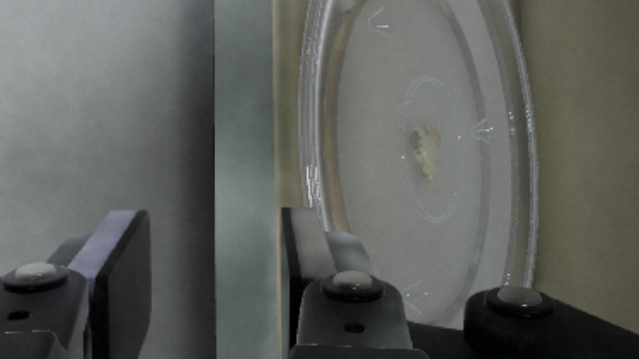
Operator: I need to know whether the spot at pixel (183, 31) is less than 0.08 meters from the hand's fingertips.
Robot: no
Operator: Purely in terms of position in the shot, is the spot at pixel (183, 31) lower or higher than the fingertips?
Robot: higher
